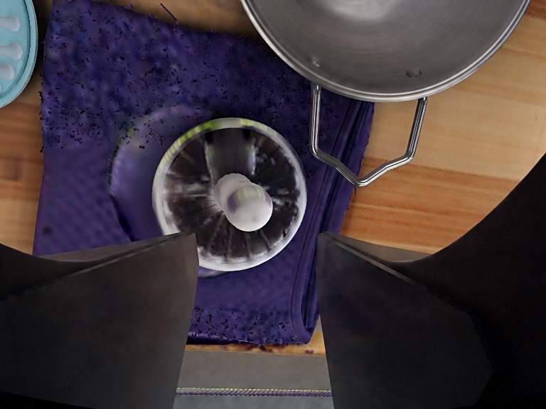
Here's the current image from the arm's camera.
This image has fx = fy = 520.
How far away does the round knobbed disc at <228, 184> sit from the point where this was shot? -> 148 mm
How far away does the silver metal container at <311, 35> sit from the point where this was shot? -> 165 mm
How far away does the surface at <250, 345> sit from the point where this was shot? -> 198 mm
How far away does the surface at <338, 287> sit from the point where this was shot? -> 93 mm
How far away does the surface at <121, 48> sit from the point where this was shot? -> 154 mm
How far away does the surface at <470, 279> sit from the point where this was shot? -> 39 mm
